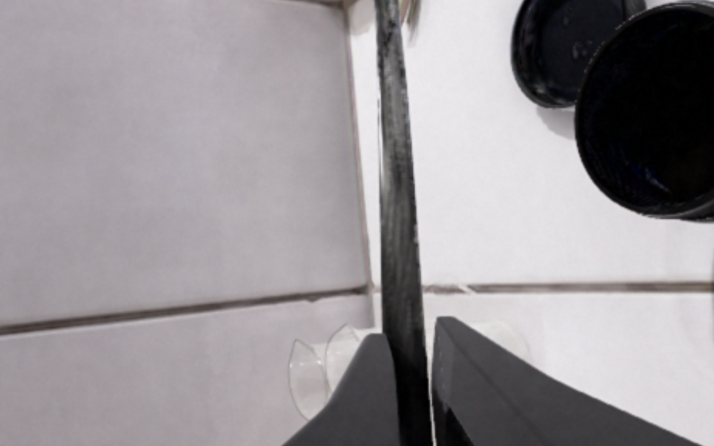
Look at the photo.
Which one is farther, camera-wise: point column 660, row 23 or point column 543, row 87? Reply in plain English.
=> That's point column 543, row 87.
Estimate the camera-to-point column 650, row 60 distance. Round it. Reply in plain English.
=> I'd estimate 0.22 m.
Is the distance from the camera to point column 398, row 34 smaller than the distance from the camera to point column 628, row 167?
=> Yes.
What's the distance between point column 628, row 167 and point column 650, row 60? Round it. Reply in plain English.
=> Best guess: 0.04 m.
